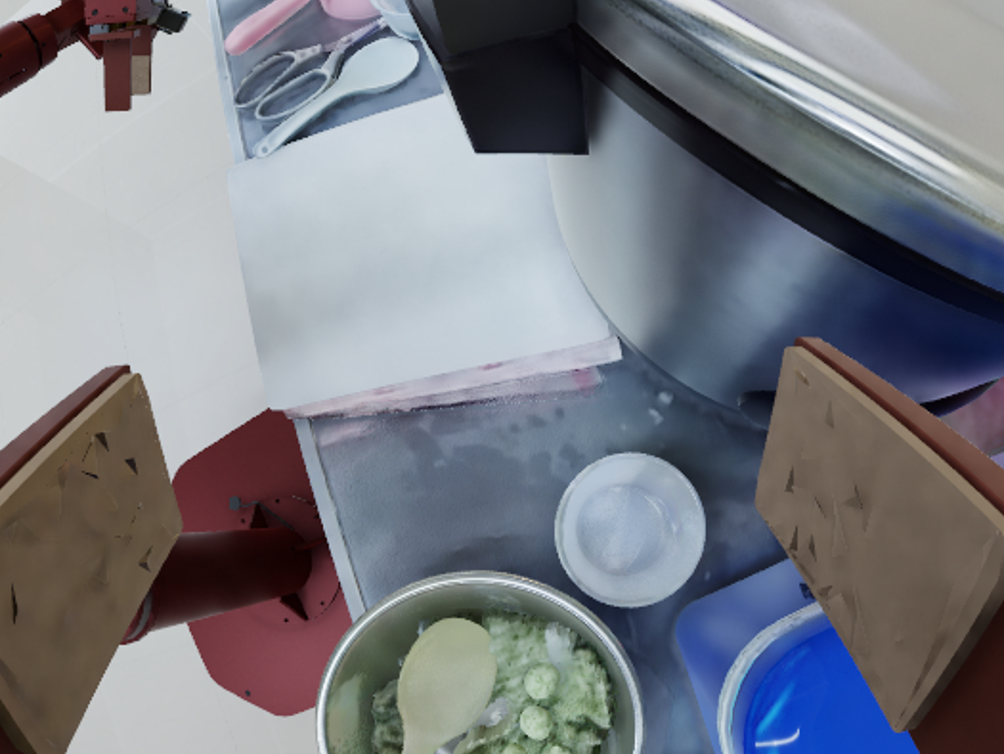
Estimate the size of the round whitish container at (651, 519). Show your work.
Real size ≈ 10.0 cm
Edge pixels: (630, 453), (630, 606)
Size in pixels = 606 - 453 = 153 px
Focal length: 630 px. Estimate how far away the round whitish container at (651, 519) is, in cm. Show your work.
Depth = focal length * real size / size in pixels = 630 * 10.0 / 153 = 41.2 cm
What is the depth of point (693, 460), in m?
0.44
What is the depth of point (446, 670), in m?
0.42
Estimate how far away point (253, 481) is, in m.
1.18
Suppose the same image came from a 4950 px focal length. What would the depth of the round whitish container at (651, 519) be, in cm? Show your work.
Depth = focal length * real size / size in pixels = 4950 * 10.0 / 153 = 323.5 cm
